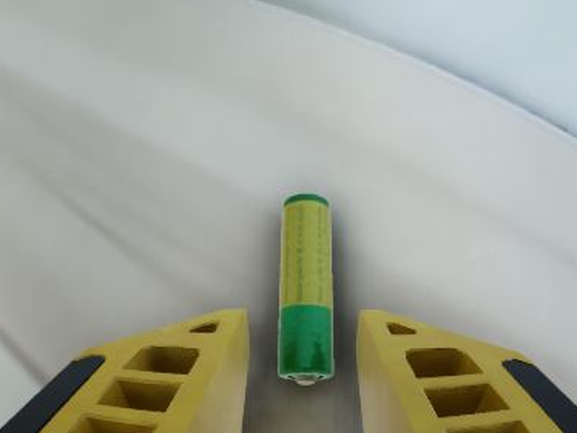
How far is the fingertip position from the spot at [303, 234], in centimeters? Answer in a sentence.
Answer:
The spot at [303, 234] is located 3 centimeters from the end effector's fingertips.
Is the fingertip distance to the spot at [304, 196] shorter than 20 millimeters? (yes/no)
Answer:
No.
